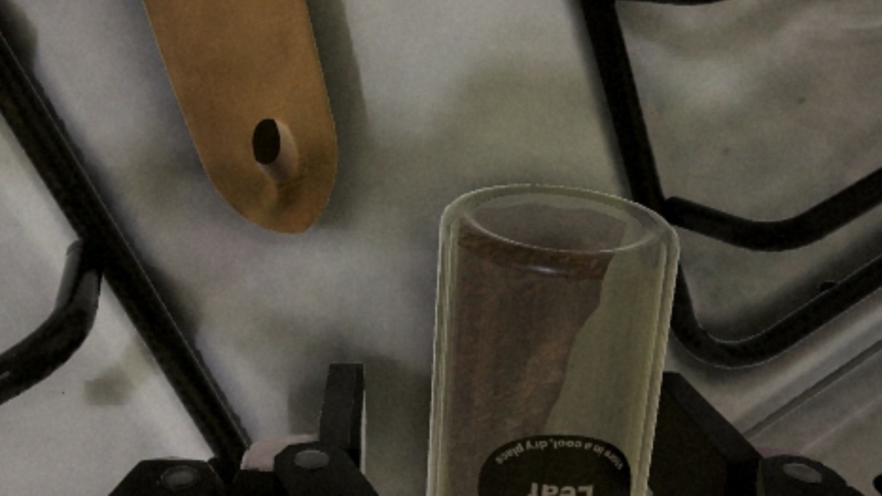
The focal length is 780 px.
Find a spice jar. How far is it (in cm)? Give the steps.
Position in the image: (574, 343)
Edge pixels: (435, 337), (666, 349)
Size in the image = √((666 - 435)² + (349 - 337)²) = 231 px
Real size ≈ 4.0 cm
Depth = focal length · real size / size in the image = 780 · 4.0 / 231 = 13.5 cm
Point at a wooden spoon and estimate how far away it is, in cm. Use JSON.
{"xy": [256, 10], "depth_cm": 12.1}
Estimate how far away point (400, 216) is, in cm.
15.7
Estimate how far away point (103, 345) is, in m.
0.166
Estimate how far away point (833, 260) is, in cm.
21.8
